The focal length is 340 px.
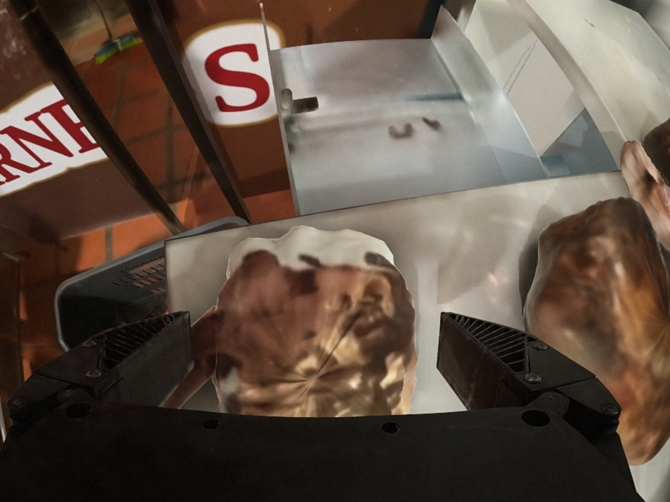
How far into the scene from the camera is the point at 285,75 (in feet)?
1.22

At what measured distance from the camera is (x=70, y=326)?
473mm

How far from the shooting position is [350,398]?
137 millimetres

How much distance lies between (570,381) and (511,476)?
0.193ft

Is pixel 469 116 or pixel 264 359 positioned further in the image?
pixel 469 116

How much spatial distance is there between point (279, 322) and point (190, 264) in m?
0.07

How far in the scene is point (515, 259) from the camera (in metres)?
0.20

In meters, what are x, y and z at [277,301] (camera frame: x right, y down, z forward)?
(-0.026, 0.023, 0.151)

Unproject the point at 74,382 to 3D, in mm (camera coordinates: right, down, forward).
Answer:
(-66, 34, 64)

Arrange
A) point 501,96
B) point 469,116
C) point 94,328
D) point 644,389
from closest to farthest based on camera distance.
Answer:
1. point 644,389
2. point 501,96
3. point 469,116
4. point 94,328

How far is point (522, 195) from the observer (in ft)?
0.69

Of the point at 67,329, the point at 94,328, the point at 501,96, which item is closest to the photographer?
the point at 501,96

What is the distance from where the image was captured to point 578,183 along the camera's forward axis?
21.6 centimetres

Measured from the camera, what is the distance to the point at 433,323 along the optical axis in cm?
18.1

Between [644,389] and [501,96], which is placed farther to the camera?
[501,96]

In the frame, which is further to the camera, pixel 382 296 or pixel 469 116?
pixel 469 116

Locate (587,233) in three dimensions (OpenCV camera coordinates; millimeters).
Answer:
(140, -9, 151)

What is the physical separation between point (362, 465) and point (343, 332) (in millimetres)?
114

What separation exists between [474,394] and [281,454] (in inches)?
3.42

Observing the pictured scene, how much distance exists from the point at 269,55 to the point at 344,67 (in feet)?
0.42

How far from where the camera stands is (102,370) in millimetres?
73

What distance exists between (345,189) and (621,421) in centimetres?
29.2

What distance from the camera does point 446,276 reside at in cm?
19.0
